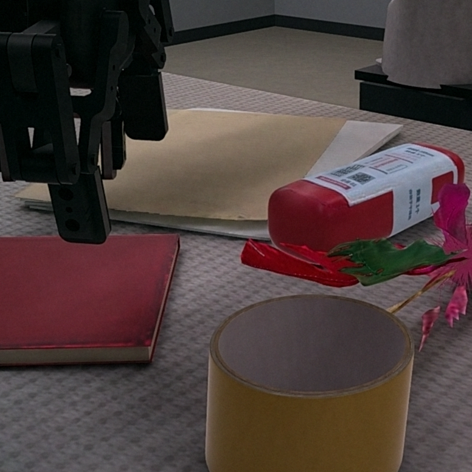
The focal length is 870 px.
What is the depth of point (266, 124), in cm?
81.6
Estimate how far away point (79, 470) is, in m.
0.359
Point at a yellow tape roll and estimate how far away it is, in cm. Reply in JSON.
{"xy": [339, 388], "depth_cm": 40.2}
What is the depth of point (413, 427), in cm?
38.8
